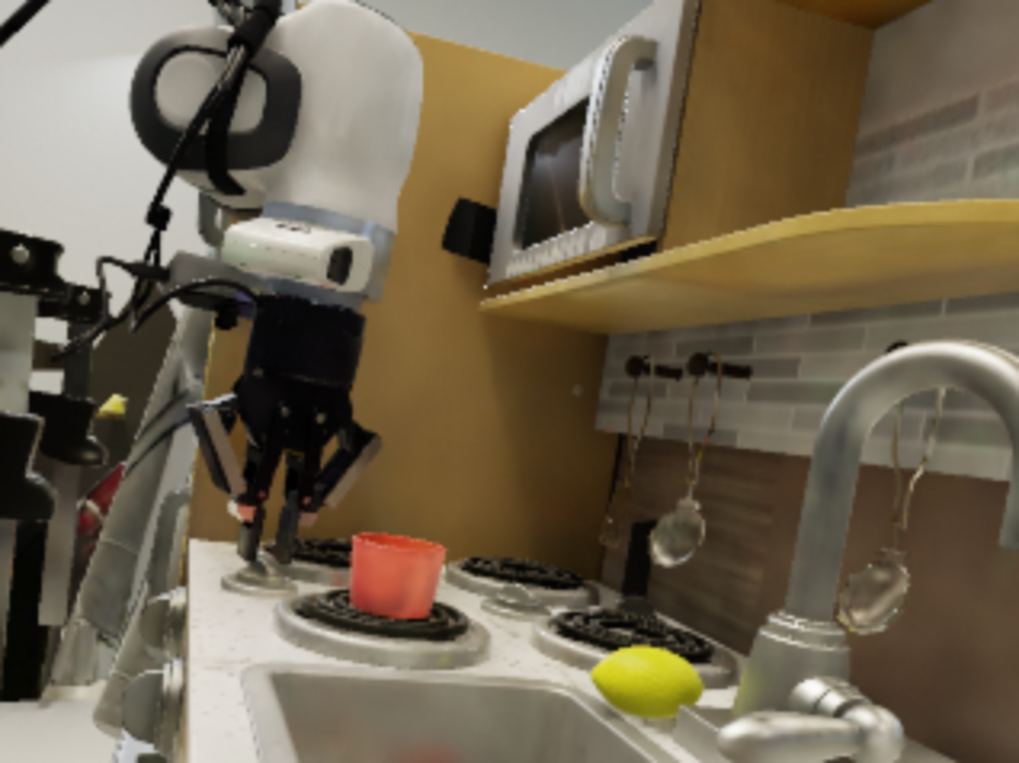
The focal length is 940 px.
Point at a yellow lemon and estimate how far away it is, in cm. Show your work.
Location: (616, 681)
Edge pixels: (593, 682), (701, 682)
Span in the image = 701 − 593 = 108 px
Actual span ≈ 5.3 cm
Distance = focal length × actual span ÷ span in the image = 940 × 5.3 ÷ 108 = 46.1 cm
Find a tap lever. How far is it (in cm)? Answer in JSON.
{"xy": [857, 716], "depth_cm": 36.0}
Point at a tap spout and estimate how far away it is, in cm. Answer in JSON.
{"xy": [930, 367], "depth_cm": 36.2}
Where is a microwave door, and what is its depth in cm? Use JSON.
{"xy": [600, 161], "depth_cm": 55.6}
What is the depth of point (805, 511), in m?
0.400
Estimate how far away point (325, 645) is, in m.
0.504
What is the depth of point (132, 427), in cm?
247.3
